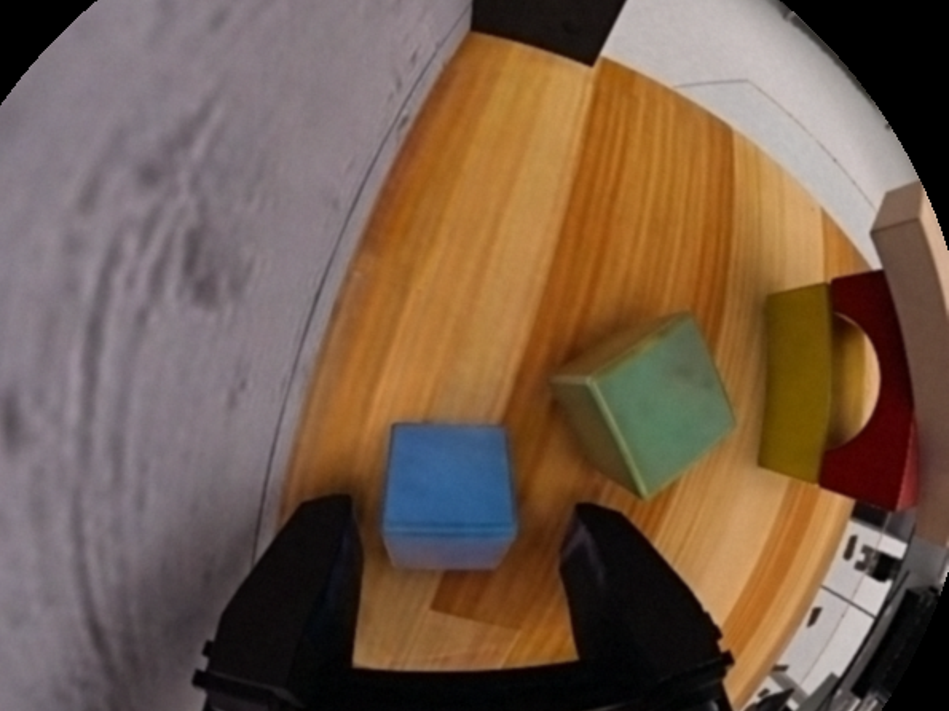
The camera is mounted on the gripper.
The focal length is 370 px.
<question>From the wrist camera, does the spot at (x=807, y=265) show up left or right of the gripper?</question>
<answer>From what I can see, right.</answer>
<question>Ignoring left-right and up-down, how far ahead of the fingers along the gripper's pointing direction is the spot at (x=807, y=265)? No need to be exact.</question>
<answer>The spot at (x=807, y=265): 4 centimeters.</answer>
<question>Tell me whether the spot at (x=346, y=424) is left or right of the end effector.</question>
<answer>Left, as far as I can tell.</answer>
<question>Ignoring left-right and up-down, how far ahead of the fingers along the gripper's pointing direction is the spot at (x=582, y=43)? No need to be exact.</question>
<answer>Around 6 centimeters to go.</answer>
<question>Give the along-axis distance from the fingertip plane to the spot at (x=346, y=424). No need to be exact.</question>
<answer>The spot at (x=346, y=424) is 2 centimeters ahead.</answer>
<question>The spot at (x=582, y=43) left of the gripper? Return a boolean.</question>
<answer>False</answer>
